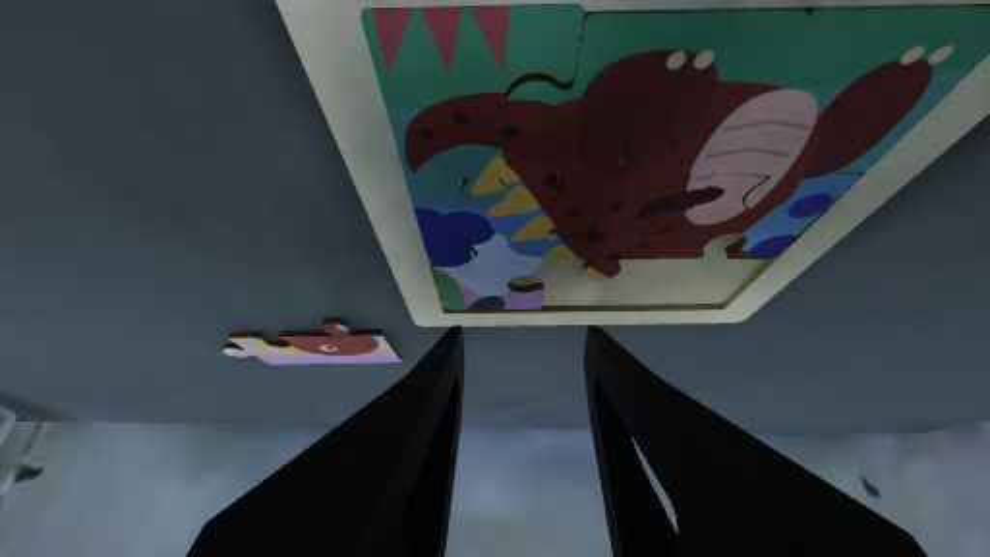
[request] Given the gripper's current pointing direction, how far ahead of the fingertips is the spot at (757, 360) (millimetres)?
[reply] about 49 millimetres
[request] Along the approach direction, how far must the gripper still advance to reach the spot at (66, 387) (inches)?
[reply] about 2.1 inches
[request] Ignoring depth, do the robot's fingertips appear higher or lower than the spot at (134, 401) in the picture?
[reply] higher
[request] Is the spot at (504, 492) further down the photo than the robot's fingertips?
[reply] yes
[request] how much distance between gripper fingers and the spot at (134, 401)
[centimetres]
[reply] about 25.7 centimetres
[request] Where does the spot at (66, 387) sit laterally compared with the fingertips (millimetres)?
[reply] 237 millimetres to the left
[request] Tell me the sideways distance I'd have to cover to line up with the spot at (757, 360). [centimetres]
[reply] 10.9 centimetres to the right
